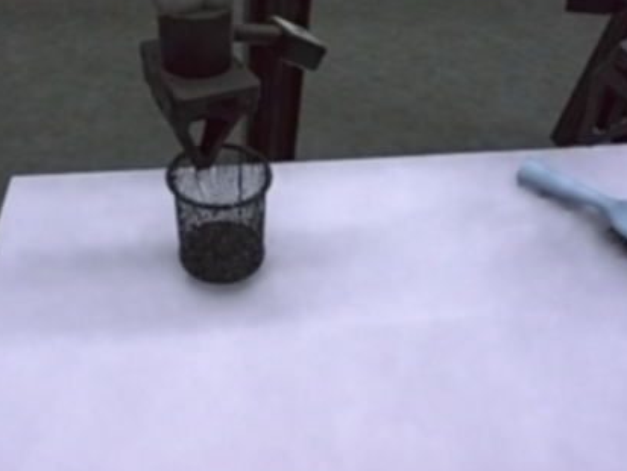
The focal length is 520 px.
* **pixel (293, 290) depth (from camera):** 49.6 cm.
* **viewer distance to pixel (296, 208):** 58.3 cm.
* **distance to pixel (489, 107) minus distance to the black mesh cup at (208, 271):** 164.7 cm.
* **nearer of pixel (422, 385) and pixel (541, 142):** Pixel (422, 385).
